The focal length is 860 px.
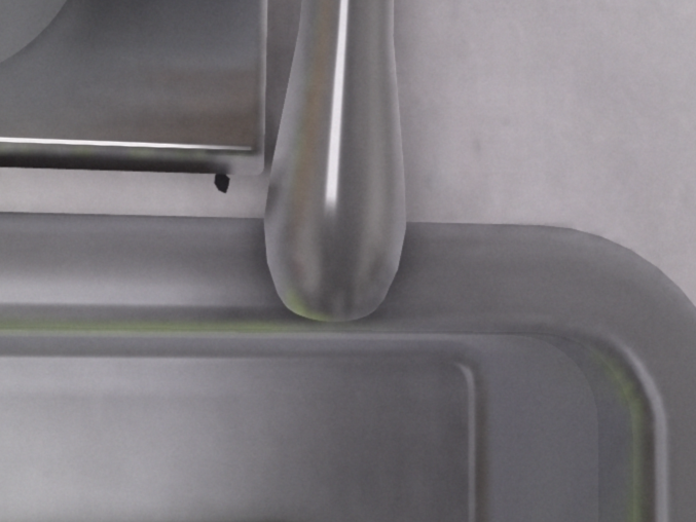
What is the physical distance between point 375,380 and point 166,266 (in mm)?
81

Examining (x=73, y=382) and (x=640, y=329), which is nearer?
(x=640, y=329)

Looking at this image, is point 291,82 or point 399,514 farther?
point 399,514

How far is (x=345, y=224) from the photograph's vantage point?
94 millimetres

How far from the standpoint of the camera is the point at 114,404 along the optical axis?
18.2 cm

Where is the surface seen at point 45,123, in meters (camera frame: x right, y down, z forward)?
(-0.036, -0.016, 0.102)

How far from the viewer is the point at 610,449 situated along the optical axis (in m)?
0.133

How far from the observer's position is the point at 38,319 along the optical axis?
0.381 feet

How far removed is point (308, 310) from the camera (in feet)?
0.329

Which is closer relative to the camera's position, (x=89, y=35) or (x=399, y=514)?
(x=89, y=35)

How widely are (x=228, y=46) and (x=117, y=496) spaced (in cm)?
11.2

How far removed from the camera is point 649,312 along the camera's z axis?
0.403 ft

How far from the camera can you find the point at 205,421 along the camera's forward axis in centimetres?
18.4

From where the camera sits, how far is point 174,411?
0.183 m

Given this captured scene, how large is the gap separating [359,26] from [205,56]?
0.97 inches

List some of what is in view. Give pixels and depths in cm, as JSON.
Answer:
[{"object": "tap lever", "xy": [316, 209], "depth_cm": 9.3}]

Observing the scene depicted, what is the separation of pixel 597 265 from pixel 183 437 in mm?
100

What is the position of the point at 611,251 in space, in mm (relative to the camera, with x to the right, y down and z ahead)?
(38, -1, 123)
